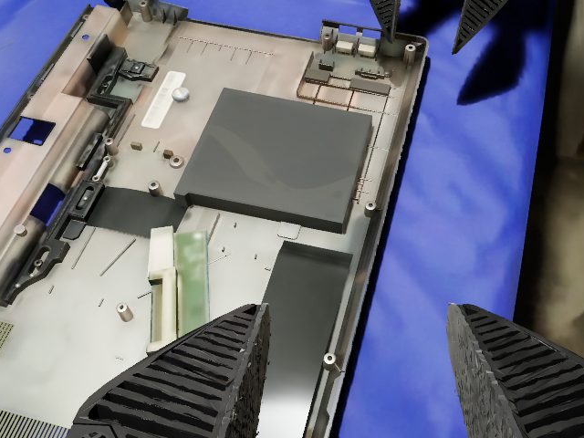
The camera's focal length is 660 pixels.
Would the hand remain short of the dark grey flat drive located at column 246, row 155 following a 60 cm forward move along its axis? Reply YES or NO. NO
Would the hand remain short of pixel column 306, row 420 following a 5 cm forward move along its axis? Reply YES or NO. YES
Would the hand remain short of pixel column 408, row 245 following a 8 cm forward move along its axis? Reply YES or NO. YES
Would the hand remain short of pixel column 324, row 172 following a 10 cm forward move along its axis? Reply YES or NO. YES
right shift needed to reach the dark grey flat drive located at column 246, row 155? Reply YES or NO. NO
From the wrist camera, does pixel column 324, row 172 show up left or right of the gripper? Going by the photo, left.
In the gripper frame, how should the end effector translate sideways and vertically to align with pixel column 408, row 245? The alignment correction needed for pixel column 408, row 245 in gripper coordinates is 3.8 cm right and 9.8 cm down.
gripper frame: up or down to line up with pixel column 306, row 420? In the gripper's own frame, the vertical direction toward pixel column 306, row 420 is down.
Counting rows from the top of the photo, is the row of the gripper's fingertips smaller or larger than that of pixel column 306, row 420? The row number is smaller for the gripper's fingertips.
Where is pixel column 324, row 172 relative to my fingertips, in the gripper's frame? The fingertips will meet pixel column 324, row 172 after a gripper-frame move of 1.2 cm left, 6.2 cm down and 22.8 cm forward.
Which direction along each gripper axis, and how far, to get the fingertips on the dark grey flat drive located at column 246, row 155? It's 5.9 cm left, 5.6 cm down and 23.8 cm forward.
